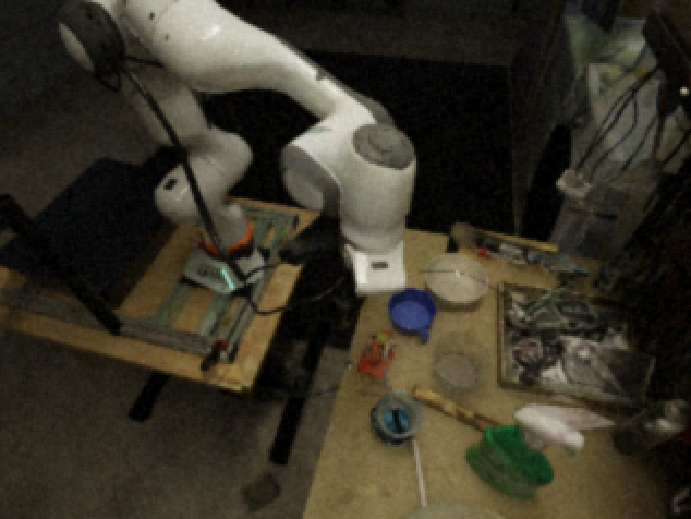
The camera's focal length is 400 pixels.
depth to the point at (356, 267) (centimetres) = 50.1
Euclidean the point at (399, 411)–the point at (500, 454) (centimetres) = 19.9
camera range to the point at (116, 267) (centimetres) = 100.4
